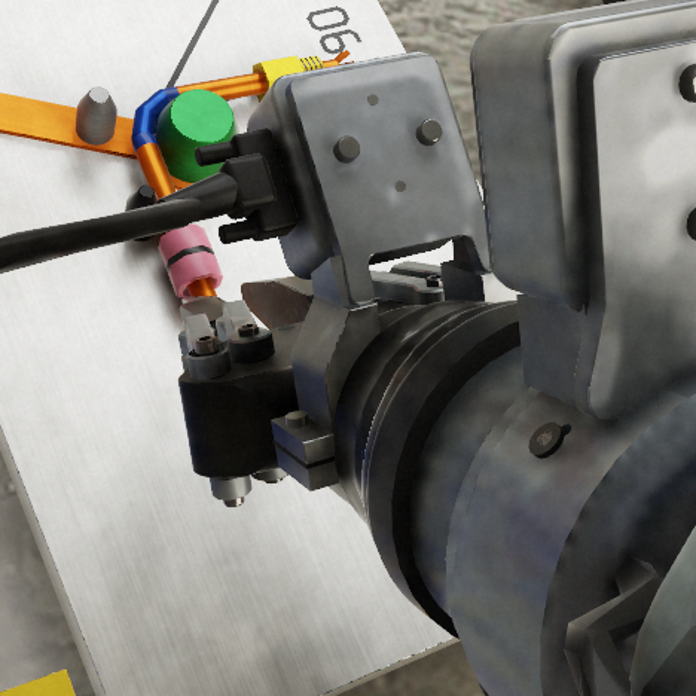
**Question:** I want to know how far the pink grommet near (192, 243) is from the camera.
(A) 24.7 centimeters
(B) 77.8 centimeters
(C) 43.9 centimeters
**Answer:** (C)

**Question:** What is the depth value of the spot at pixel (454, 152)?
(A) 28.9 centimeters
(B) 14.0 centimeters
(C) 41.6 centimeters
(D) 20.1 centimeters
**Answer:** (A)

**Question:** From the camera's viewpoint, is the spot at pixel (194, 487) closer in than the spot at pixel (220, 482)?
(A) Yes
(B) No
**Answer:** (B)

**Question:** Could you estimate how far the spot at pixel (284, 3) is from the camera?
(A) 51.4 centimeters
(B) 104.1 centimeters
(C) 36.1 centimeters
(D) 73.2 centimeters
**Answer:** (A)

